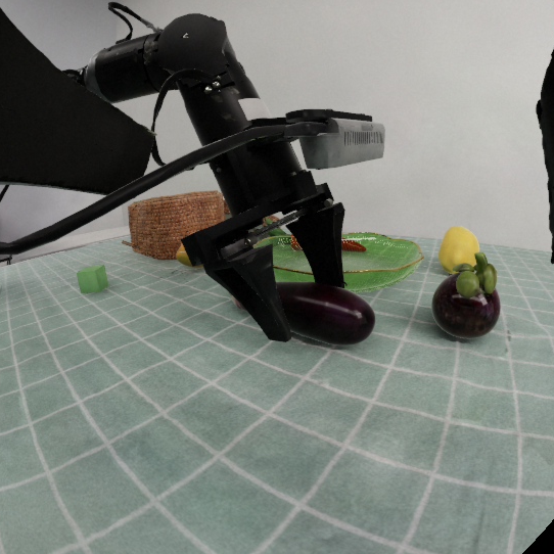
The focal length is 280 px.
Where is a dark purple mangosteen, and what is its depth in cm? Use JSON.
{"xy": [474, 312], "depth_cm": 15.0}
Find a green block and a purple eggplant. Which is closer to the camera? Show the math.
Green block: pixel (90, 277), depth ≈ 36.6 cm
Purple eggplant: pixel (339, 324), depth ≈ 18.0 cm
Comparison: 18.0 < 36.6
Closer: purple eggplant
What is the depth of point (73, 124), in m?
0.061
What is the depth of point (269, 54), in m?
0.722
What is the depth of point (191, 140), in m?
1.049
